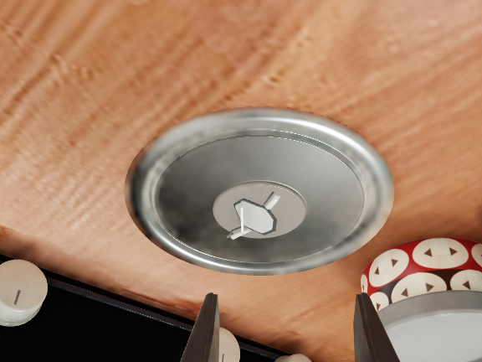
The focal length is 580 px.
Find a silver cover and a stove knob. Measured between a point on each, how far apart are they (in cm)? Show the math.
Silver cover: pixel (210, 191), depth ~ 21.4 cm
Stove knob: pixel (7, 294), depth ~ 22.8 cm
Difference in the image plane ~ 9.1 cm
Depth difference = 22.8 - 21.4 = 1.4 cm
Distance = sqrt(difference in the image plane**2 + depth difference**2) = sqrt(9.1**2 + 1.4**2) = 9.2 cm
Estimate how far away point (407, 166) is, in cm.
20.8
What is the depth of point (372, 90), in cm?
18.1
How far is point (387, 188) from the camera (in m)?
0.214
